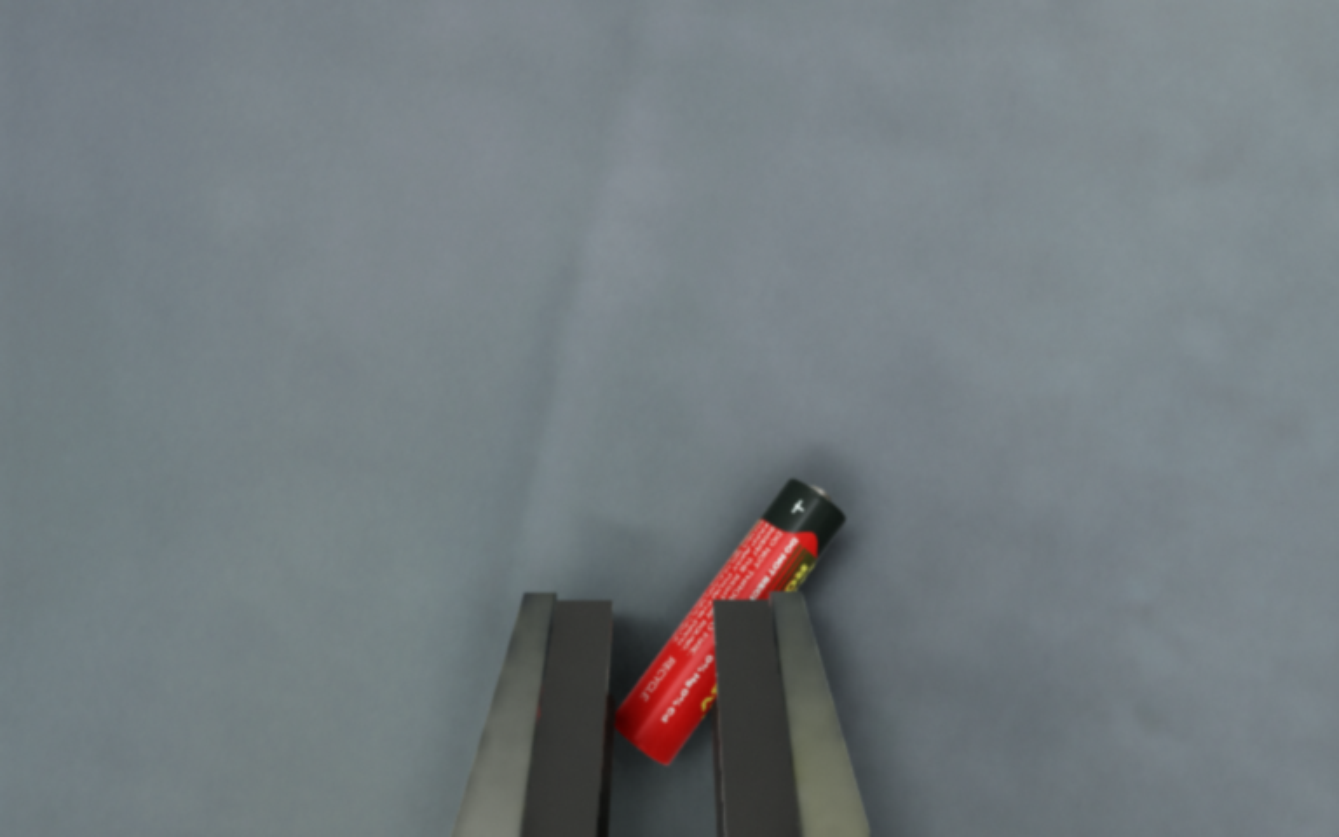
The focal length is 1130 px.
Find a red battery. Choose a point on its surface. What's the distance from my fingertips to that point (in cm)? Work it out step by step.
Where the fingertips would meet: pixel (662, 666), depth ≈ 15.5 cm
Red battery: pixel (783, 541), depth ≈ 15.8 cm
Forward = object depth - fingertip depth = 15.8 - 15.5 = 0.3 cm
Right of the fingertips ≈ 1.7 cm
Down from the fingertips ≈ -1.7 cm
Total distance = sqrt(forward^2 + right^2 + down^2) = sqrt(0.3^2 + 1.7^2 + (-1.7)^2) = 2.4 cm
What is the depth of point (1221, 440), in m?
0.17
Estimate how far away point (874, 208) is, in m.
0.19
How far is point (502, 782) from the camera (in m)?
0.12
